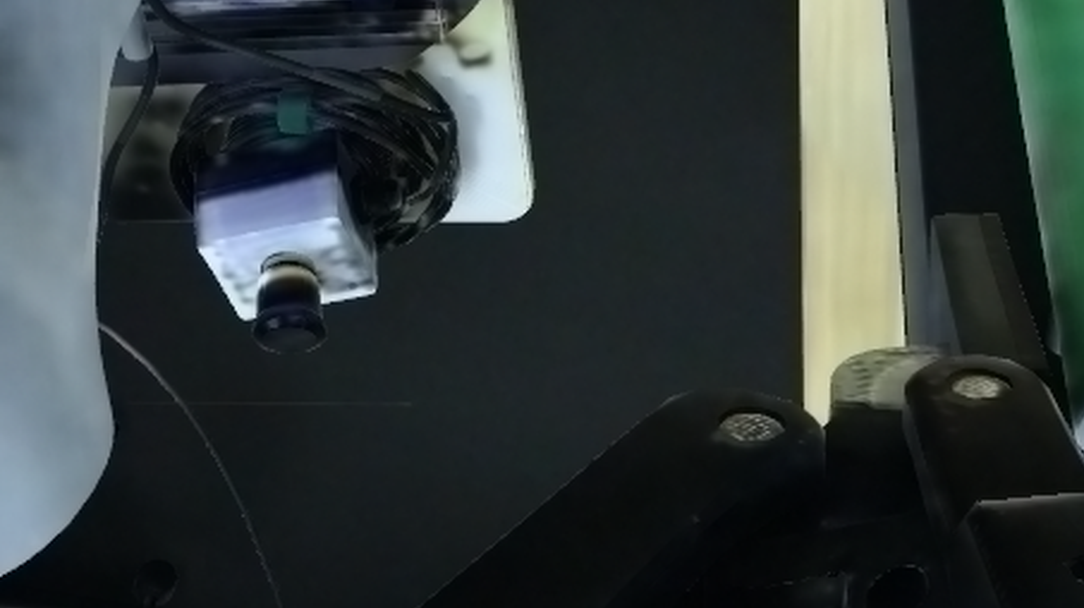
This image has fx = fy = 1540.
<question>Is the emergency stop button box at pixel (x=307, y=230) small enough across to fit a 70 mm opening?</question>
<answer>no</answer>
